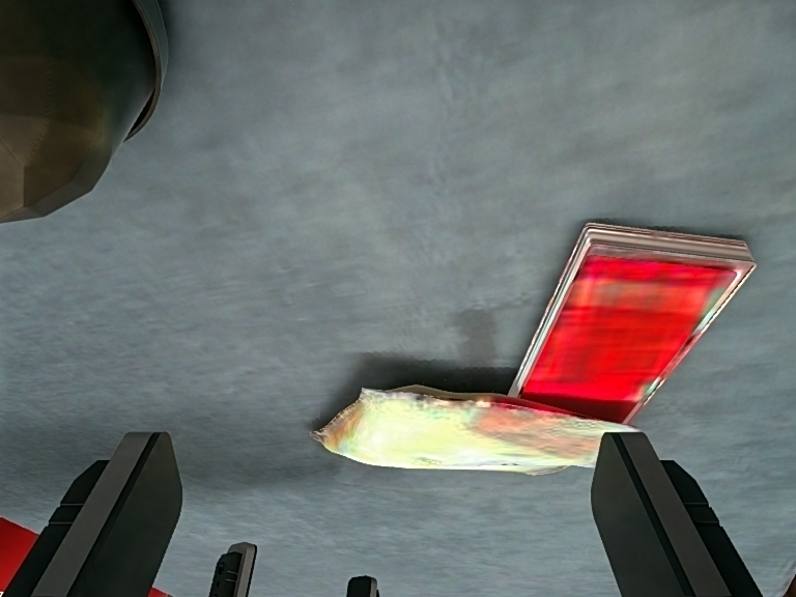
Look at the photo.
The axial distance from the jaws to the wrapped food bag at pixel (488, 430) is 0.161 m.
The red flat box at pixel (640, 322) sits 0.196 m from the gripper's fingertips.
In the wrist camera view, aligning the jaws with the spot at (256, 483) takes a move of 0.108 m left and 0.266 m down.
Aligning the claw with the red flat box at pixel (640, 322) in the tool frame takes 0.116 m right and 0.058 m down.
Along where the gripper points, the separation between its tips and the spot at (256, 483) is 0.249 m.
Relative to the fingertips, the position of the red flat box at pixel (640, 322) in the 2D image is higher.
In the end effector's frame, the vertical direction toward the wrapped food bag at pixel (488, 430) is down.
